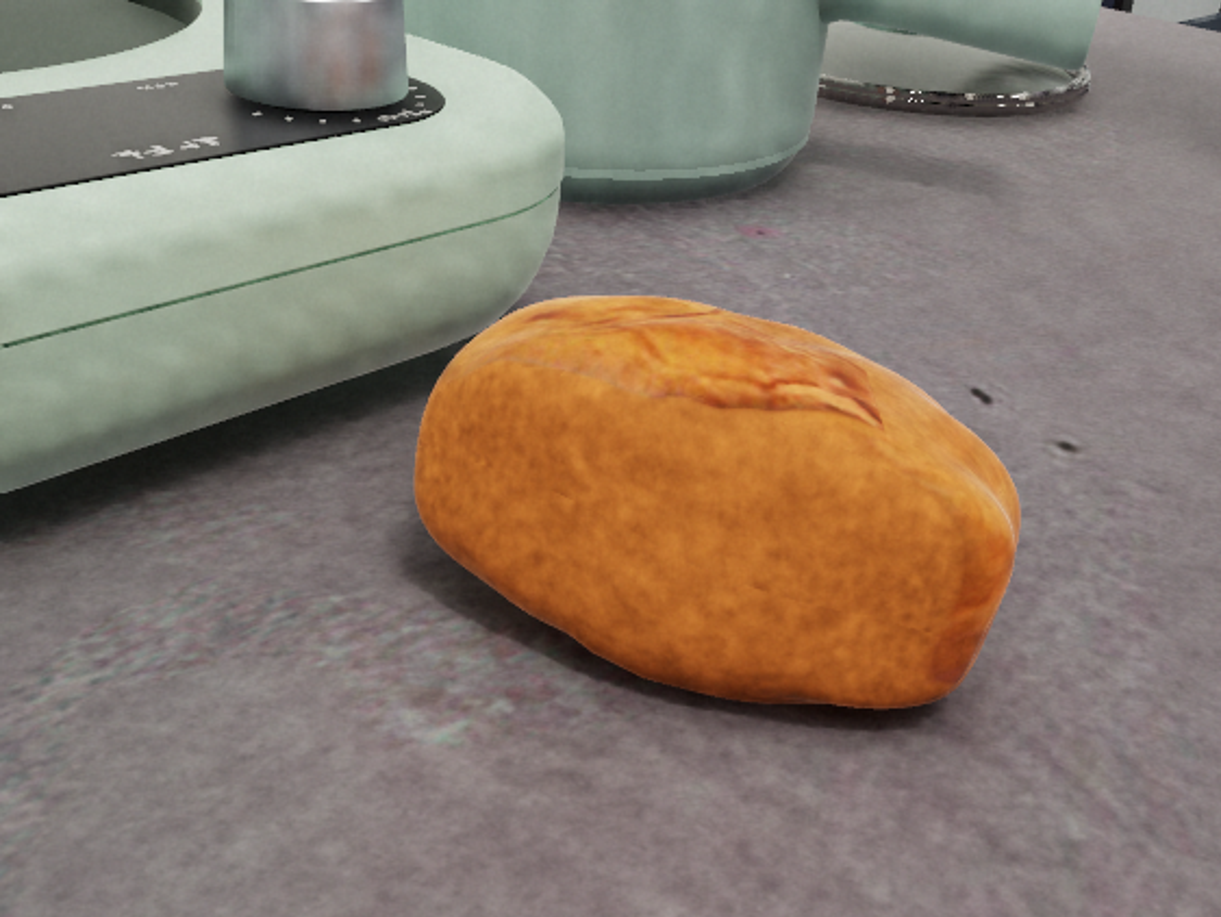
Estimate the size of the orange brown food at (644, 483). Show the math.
Actual span ≈ 8.9 cm
Opposite edges: (419, 427), (1011, 575)
Span in pixels = √((1011 - 419)² + (575 - 427)²) = 610 px
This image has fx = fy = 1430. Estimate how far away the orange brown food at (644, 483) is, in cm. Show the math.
Distance = focal length × actual span / span in pixels = 1430 × 8.9 / 610 = 20.9 cm
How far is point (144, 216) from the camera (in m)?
0.216
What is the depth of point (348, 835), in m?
0.183
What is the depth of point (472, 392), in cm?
20.7
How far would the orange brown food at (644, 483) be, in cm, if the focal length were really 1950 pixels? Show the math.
Distance = focal length × actual span / span in pixels = 1950 × 8.9 / 610 = 28.5 cm
